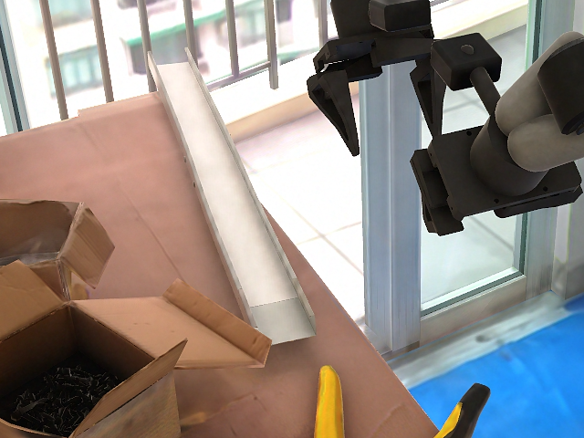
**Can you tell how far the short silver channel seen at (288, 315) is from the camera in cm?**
95.1 cm.

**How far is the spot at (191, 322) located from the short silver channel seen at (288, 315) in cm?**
8.9 cm.

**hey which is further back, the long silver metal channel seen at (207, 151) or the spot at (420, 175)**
The long silver metal channel seen at (207, 151).

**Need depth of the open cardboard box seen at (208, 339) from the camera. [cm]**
87.9 cm.

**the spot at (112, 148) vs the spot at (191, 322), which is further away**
The spot at (112, 148).

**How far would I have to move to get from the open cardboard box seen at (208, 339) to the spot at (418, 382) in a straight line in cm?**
113.4 cm.

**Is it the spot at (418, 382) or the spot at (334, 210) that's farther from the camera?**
The spot at (334, 210).

